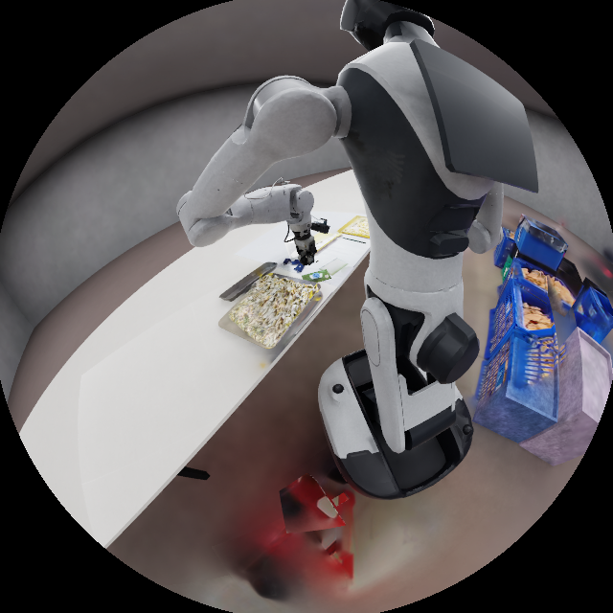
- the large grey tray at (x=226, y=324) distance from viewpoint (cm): 69.9
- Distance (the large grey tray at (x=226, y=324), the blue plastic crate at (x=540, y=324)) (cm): 189.6
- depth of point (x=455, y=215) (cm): 28.2
